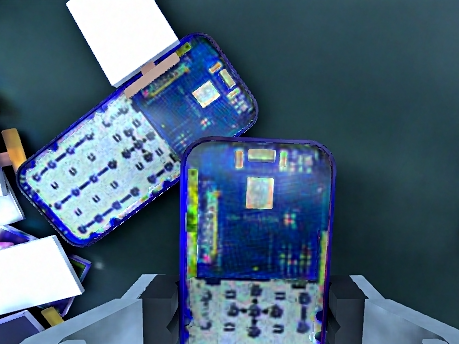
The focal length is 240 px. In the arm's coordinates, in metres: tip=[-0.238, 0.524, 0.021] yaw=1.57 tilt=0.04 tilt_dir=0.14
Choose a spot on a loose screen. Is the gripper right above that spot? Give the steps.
Loose screen: pixel (42, 266)
Going straight down, the gripper lands at: (251, 247)
Gap right in the picture: about -0.104 m
Gap up in the picture: about -0.007 m
Picture right, in the arm's axes = (cos(yaw), sin(yaw)) = (cos(1.57), sin(1.57)) = (0.001, 1.000)
Picture up, in the arm's axes = (-sin(yaw), cos(yaw)) = (-1.000, 0.001)
Move = gap right * picture right + gap up * picture up = -0.104 * (0.001, 1.000) + (-0.007) * (-1.000, 0.001) = (0.007, -0.104) m
Goal = tip + move = (-0.238, 0.524) + (0.007, -0.104) = (-0.231, 0.420) m
Distance to move = sqrt(0.007^2 + (-0.104)^2) = 0.104 m
Lined up (within 0.02 m)? 0.104 >= 0.02, so no
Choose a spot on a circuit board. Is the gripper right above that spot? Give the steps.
Circuit board: pixel (110, 189)
Going straight down, the gripper lands at: (251, 247)
Gap right in the picture: about -0.067 m
Gap up in the picture: about 0.033 m
Picture right, in the arm's axes = (cos(yaw), sin(yaw)) = (cos(1.57), sin(1.57)) = (0.001, 1.000)
Picture up, in the arm's axes = (-sin(yaw), cos(yaw)) = (-1.000, 0.001)
Move = gap right * picture right + gap up * picture up = -0.067 * (0.001, 1.000) + 0.033 * (-1.000, 0.001) = (-0.033, -0.067) m
Goal = tip + move = (-0.238, 0.524) + (-0.033, -0.067) = (-0.271, 0.457) m
Distance to move = sqrt((-0.033)^2 + (-0.067)^2) = 0.075 m
Lined up (within 0.02 m)? 0.075 >= 0.02, so no
